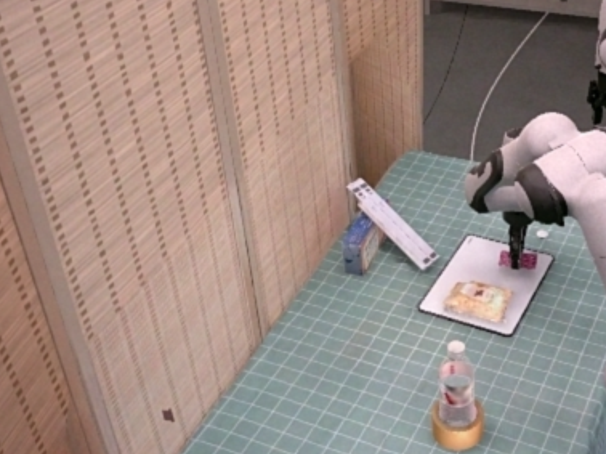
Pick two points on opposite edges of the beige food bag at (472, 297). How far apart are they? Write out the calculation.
Real size: about 12.7 cm
Edge pixels: (450, 292), (506, 306)
Size in the image = sqrt((506 - 450)^2 + (306 - 292)^2) = 58 px
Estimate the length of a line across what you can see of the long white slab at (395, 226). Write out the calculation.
Real size: about 26.7 cm
Edge pixels: (351, 183), (431, 262)
Size in the image = sqrt((431 - 351)^2 + (262 - 183)^2) = 112 px
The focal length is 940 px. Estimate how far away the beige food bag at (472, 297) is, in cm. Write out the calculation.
Depth = focal length * real size / size in the image = 940 * 12.7 / 58 = 205.8 cm
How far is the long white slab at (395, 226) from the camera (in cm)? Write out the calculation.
Depth = focal length * real size / size in the image = 940 * 26.7 / 112 = 224.1 cm
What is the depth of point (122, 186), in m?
1.473
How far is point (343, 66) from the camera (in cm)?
218.2
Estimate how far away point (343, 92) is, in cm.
220.9
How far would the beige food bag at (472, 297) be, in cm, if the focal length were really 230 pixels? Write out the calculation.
Depth = focal length * real size / size in the image = 230 * 12.7 / 58 = 50.4 cm
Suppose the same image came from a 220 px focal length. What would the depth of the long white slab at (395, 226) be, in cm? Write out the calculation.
Depth = focal length * real size / size in the image = 220 * 26.7 / 112 = 52.4 cm
